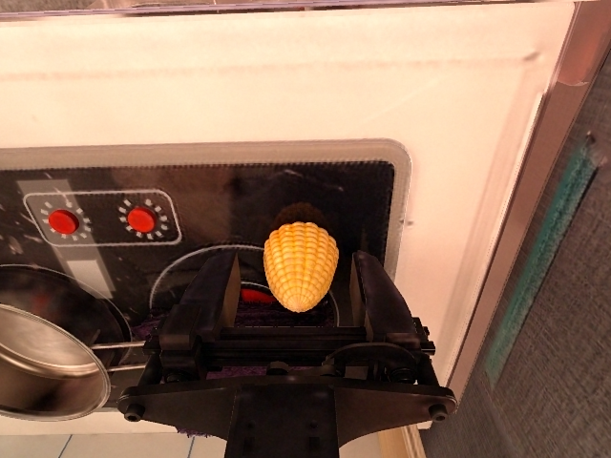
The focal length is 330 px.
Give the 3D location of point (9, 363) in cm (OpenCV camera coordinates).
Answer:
(-18.4, 8.3, 20.7)

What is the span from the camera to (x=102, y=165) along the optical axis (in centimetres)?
14.3

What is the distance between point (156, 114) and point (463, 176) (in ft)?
0.444

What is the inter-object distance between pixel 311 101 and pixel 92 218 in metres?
0.116

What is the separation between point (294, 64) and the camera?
0.126 meters

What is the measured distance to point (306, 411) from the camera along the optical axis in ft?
0.291

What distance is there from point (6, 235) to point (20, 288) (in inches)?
1.09

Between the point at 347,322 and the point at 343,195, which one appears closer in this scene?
the point at 343,195

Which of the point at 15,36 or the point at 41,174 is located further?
the point at 41,174

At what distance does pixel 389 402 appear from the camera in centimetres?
10.0

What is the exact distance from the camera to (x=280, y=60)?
4.95 inches

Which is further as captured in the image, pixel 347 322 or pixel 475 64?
pixel 347 322

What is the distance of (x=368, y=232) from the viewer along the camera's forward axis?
0.162 m

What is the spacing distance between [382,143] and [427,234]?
0.183 feet

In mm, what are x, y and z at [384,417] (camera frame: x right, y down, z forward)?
(25, 59, 104)

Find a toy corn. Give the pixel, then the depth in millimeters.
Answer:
(297, 245), 144 millimeters

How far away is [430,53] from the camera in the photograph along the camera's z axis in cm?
12.5

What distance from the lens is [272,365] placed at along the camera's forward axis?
0.103 meters
